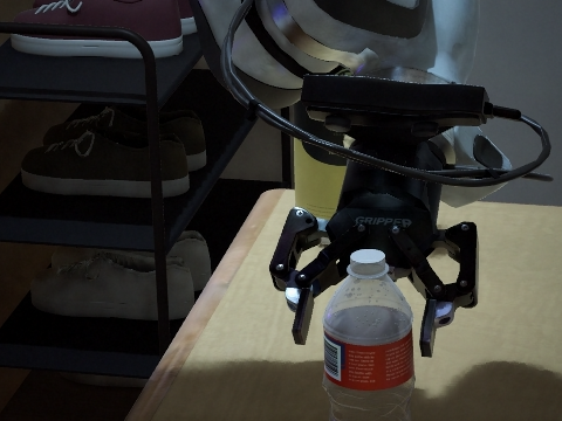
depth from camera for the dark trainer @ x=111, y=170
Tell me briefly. Along the camera's viewing axis, the dark trainer @ x=111, y=170 is 10.5 feet out.
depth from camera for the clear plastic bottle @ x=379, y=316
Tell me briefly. Along the camera's viewing axis, the clear plastic bottle @ x=379, y=316 is 5.0 feet out.
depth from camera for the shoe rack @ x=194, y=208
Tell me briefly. Along the camera's viewing axis, the shoe rack @ x=194, y=208 is 10.4 feet out.
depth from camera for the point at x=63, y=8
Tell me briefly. Along the camera's viewing axis, the point at x=63, y=8 is 10.3 feet out.
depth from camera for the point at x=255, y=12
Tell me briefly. Along the camera's viewing axis, the point at x=255, y=12 is 5.5 feet out.
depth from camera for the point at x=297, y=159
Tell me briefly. Along the camera's viewing axis, the point at x=297, y=159 is 6.7 feet out.
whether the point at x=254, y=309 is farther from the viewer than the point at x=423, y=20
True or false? True.
